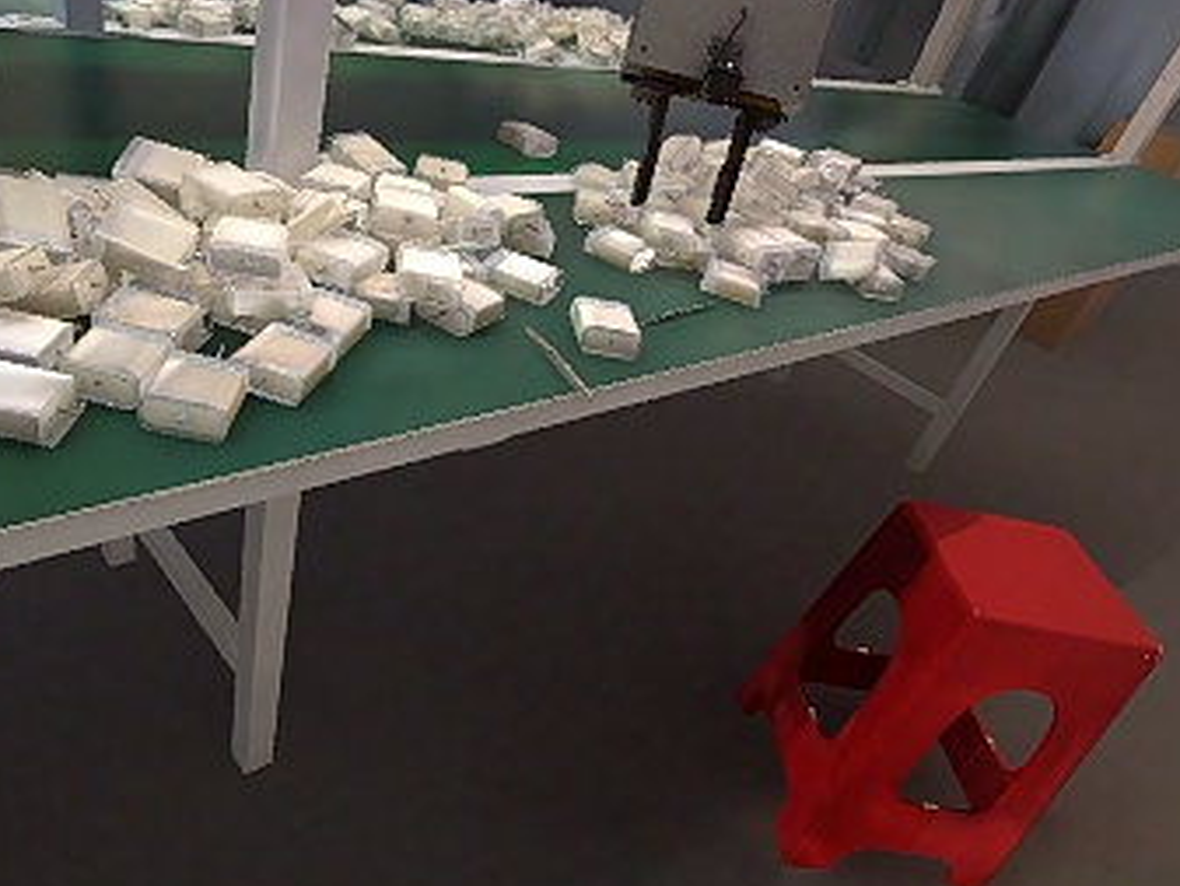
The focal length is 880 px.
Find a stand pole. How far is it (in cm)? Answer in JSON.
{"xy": [288, 40], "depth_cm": 60.7}
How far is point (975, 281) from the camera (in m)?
0.913
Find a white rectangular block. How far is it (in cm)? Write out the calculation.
Location: (421, 267)
Edge pixels: (396, 270), (462, 281)
Span in pixels = √((462 - 396)² + (281 - 270)²) = 67 px
Physical span ≈ 4.2 cm
Depth = focal length × physical span / span in pixels = 880 × 4.2 / 67 = 55.2 cm
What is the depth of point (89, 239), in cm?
49.4
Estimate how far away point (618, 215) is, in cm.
76.9
